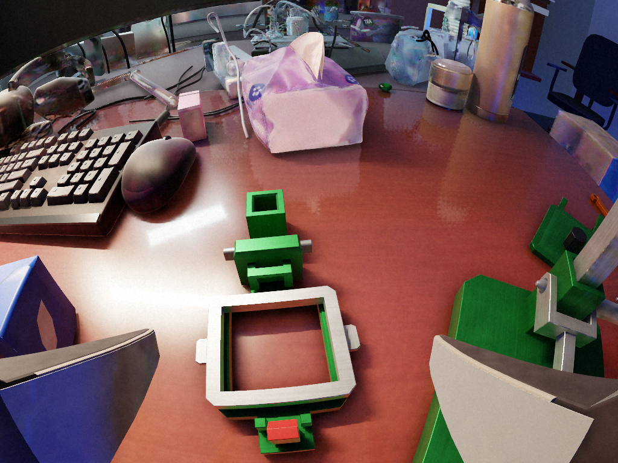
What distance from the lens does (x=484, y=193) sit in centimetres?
24.6

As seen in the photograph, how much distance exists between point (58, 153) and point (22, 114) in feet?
0.459

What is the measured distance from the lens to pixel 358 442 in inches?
4.59

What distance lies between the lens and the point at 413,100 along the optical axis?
400 millimetres

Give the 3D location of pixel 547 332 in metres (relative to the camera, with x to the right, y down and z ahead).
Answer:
(0.115, 0.049, 0.111)

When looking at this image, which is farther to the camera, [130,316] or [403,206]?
[403,206]

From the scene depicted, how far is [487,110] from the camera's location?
362mm

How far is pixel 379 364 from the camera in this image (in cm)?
14.5

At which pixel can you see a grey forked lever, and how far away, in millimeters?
[564,328], 103 millimeters

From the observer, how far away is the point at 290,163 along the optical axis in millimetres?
273

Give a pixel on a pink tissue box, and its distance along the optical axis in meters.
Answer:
[294,106], 0.252 meters

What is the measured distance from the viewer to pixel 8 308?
3.61 inches

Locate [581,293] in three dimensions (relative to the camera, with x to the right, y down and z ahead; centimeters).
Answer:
(12.7, 2.9, 10.0)

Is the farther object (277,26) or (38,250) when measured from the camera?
(277,26)

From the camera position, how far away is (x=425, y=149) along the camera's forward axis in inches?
11.66

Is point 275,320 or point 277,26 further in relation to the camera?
point 277,26

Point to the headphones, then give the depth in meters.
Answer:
(68, 95), 0.323 meters

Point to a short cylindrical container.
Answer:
[458, 76]

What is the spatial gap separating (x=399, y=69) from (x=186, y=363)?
493 mm

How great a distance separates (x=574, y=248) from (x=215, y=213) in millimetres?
286

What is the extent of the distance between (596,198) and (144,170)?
1.547 feet
